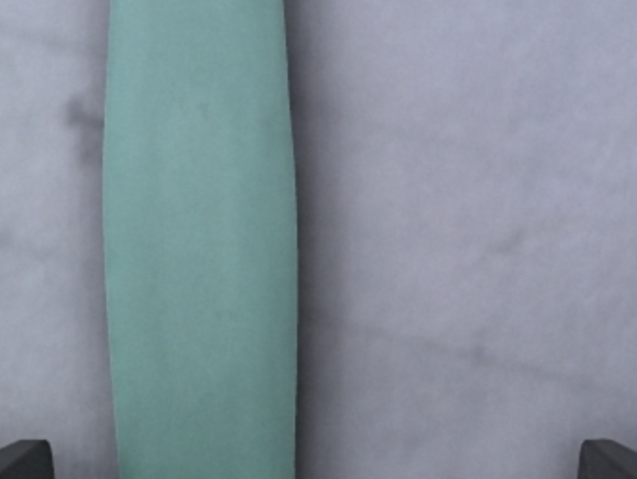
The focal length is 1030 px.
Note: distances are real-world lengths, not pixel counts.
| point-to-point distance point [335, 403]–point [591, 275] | 28 mm |
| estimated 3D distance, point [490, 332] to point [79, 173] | 43 mm |
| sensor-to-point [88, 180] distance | 100 mm |
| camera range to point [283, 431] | 96 mm |
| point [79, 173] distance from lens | 100 mm |
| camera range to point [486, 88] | 99 mm |
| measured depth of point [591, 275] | 101 mm |
